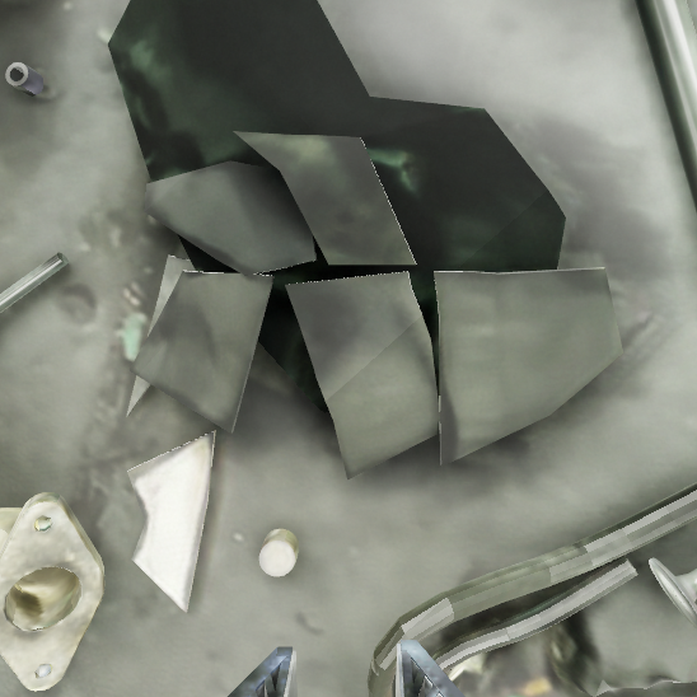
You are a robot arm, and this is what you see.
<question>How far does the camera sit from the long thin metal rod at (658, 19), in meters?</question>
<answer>0.147 meters, roughly.</answer>
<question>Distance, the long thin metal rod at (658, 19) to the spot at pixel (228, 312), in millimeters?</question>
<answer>154 millimeters</answer>
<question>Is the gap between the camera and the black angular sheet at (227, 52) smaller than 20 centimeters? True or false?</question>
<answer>true</answer>
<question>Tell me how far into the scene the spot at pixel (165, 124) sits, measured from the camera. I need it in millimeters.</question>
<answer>The spot at pixel (165, 124) sits about 176 millimeters away.</answer>
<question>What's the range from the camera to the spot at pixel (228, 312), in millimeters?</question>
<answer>Roughly 165 millimeters.</answer>
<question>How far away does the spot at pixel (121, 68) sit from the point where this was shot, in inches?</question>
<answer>Around 7.1 inches.</answer>
